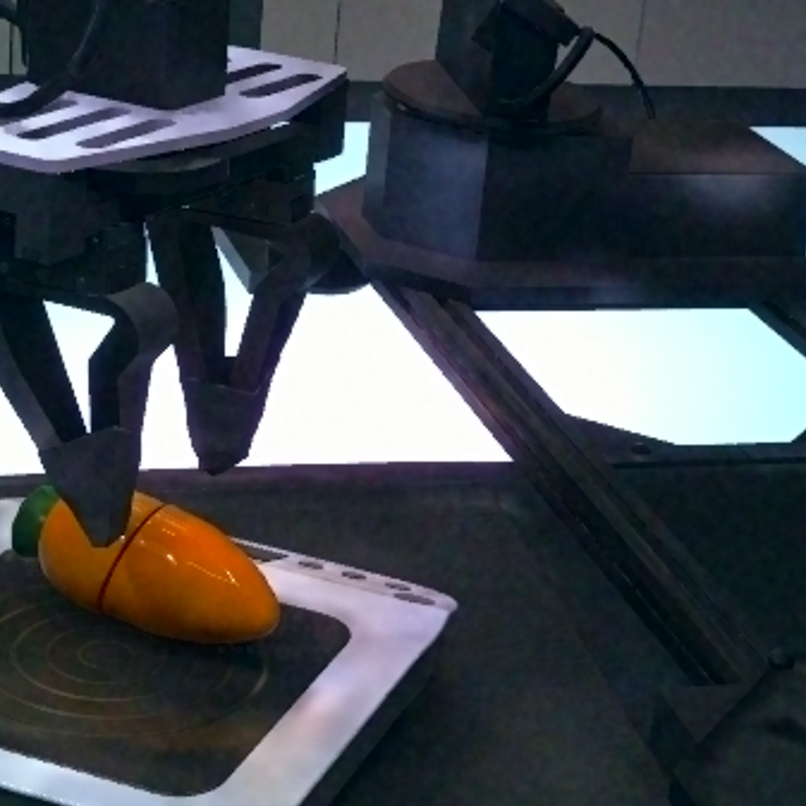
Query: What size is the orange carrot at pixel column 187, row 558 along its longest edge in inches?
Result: 1.8 in
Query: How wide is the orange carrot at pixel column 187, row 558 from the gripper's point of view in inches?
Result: 1.3 in
